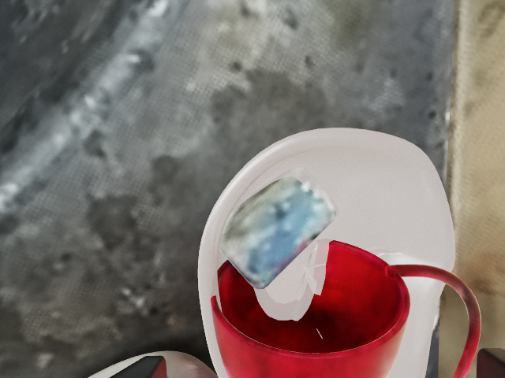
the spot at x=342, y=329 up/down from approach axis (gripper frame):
Down: 1.6 centimetres.
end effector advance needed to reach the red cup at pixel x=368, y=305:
5.1 centimetres.
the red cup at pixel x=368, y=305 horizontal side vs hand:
Right.
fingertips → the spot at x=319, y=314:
6.4 centimetres.
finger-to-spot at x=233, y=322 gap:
5.4 centimetres.
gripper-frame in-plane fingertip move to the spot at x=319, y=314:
Right: 0.7 centimetres / down: 1.3 centimetres.
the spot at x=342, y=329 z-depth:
16.3 centimetres.
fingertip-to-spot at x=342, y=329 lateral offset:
Right: 1.4 centimetres.
